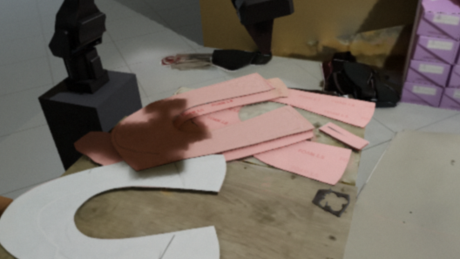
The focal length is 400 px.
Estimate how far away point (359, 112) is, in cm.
67.4
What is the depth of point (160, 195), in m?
0.541
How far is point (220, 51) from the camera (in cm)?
234.3
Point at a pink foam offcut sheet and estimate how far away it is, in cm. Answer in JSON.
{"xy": [197, 112], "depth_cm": 70.3}
